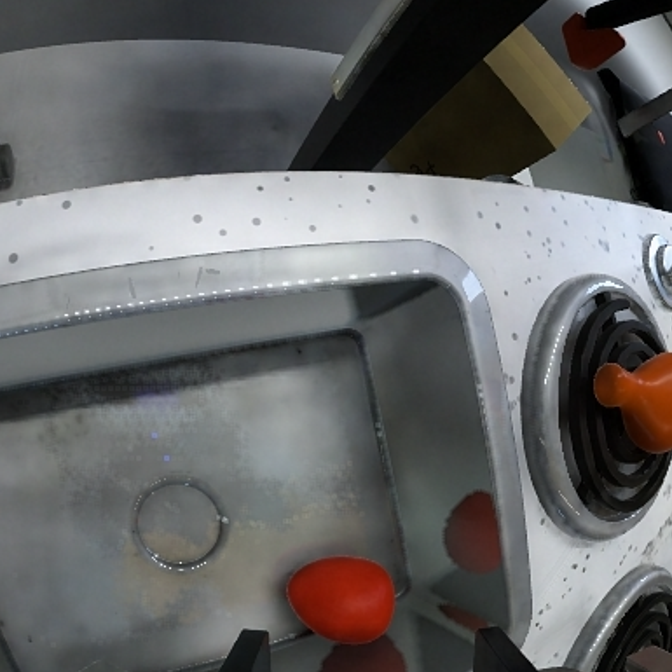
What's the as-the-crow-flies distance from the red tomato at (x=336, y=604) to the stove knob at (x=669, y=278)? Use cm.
26 centimeters

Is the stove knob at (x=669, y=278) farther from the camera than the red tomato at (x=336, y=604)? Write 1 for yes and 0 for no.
1

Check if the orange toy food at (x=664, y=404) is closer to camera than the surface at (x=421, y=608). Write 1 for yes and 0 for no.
1

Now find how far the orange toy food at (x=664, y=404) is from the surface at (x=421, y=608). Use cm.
15 centimeters

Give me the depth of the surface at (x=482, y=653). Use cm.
9 centimeters

